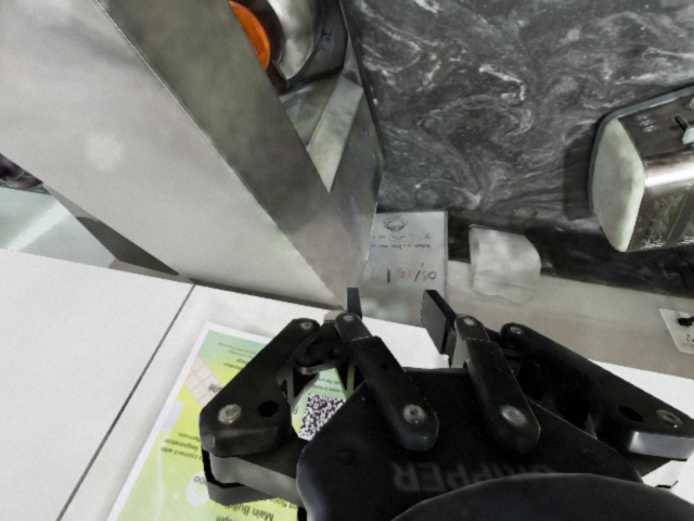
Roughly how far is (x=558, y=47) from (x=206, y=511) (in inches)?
30.45

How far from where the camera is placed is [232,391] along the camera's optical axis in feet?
0.256

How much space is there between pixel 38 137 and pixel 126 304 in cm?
22.0

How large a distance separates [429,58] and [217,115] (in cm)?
46.4

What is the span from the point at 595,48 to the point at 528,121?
128mm

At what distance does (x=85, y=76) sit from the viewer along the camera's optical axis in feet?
0.528

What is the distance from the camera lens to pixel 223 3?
0.655 ft

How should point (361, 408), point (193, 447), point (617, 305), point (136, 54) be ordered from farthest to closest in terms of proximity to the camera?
point (617, 305), point (193, 447), point (136, 54), point (361, 408)

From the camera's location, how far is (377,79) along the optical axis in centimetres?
53.0

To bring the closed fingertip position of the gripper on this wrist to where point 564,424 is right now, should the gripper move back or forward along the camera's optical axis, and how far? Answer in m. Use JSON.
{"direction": "back", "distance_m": 0.095}

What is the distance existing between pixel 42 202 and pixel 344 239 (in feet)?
3.795

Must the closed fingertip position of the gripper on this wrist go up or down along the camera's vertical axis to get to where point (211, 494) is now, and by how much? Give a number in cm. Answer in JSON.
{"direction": "down", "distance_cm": 3.8}

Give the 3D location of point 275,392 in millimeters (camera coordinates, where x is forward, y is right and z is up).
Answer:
(78, -21, -38)

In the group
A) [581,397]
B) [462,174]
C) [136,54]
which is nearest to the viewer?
[581,397]

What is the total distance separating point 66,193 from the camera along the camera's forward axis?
270 millimetres

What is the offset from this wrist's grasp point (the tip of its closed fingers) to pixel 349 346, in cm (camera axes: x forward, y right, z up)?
(-6.9, -2.6, -0.6)

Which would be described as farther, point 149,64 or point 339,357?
point 149,64

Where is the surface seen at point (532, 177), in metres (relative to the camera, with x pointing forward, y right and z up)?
(0.635, 0.441, 0.197)

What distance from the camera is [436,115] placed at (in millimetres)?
563

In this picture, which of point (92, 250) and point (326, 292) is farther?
point (92, 250)

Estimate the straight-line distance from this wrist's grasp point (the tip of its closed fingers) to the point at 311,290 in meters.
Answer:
0.187

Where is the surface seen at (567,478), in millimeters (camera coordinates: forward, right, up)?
(37, 30, -30)

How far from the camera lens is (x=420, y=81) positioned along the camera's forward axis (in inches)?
20.41

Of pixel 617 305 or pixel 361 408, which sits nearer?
pixel 361 408

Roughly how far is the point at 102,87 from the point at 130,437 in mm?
319

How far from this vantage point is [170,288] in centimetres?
37.2

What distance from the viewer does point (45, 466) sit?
0.263 metres
